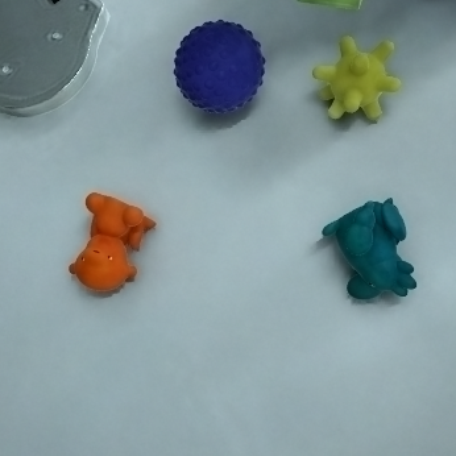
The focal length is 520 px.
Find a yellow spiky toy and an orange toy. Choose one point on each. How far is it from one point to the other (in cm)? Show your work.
Yellow spiky toy: pixel (353, 85), depth ≈ 44.8 cm
Orange toy: pixel (96, 269), depth ≈ 45.7 cm
Difference across the image ≈ 27.2 cm
Depth difference = 45.7 − 44.8 = 0.9 cm
Straight-line distance = √(difference across the image² + depth difference²) = √(27.2² + 0.9²) = 27.2 cm
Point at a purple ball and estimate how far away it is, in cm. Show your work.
Pixel: (235, 63)
Opposite edges: (220, 20), (220, 112)
Apparent size = 112 − 20 = 92 px
Real size ≈ 8.2 cm
Distance from the camera = focal length × real size ÷ apparent size = 520 × 8.2 ÷ 92 = 46.3 cm
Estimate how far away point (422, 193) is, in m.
0.446
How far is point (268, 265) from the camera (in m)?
0.456
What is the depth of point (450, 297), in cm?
41.1
